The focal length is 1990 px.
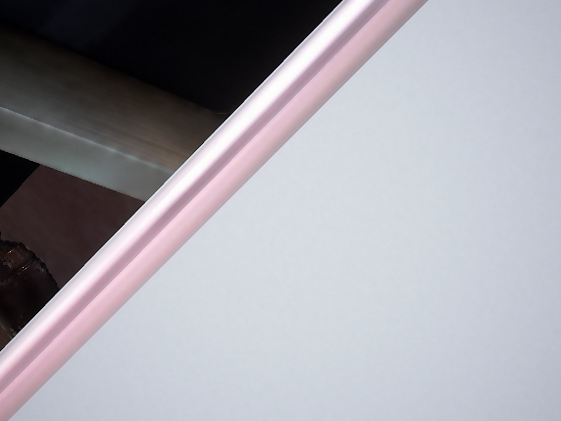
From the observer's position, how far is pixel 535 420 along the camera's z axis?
39.0 cm

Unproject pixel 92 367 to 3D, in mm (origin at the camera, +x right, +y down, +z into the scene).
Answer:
(-39, 33, 417)

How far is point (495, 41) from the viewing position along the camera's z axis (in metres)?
0.373

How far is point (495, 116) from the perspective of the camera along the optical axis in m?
0.377

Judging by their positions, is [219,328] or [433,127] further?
[219,328]

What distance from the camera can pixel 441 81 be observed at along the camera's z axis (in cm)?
37.8

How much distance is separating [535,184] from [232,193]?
6.1cm

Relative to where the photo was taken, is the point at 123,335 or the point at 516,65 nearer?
the point at 516,65

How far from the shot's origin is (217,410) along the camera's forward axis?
1.347 feet

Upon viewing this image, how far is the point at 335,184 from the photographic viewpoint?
390 millimetres

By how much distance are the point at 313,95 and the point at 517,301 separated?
0.184 feet

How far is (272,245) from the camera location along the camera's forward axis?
1.303 ft

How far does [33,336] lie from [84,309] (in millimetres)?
16

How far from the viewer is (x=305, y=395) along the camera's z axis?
0.404 m

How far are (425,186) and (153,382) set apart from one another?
0.241 ft

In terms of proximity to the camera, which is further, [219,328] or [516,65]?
[219,328]

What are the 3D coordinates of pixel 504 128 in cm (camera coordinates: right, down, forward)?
(4.2, -1.6, 37.7)

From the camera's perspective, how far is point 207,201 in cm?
39.9

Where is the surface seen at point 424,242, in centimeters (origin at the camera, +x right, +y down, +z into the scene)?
(2.8, 0.6, 38.7)

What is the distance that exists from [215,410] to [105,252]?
40 mm
